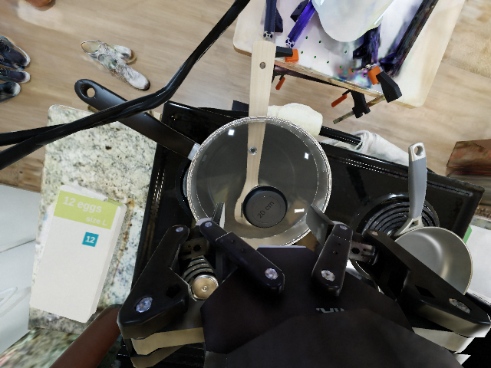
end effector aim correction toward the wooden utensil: 0.2 centimetres left, 14.6 centimetres up
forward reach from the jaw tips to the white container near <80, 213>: 14.4 centimetres
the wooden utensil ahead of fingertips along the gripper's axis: 6.5 centimetres
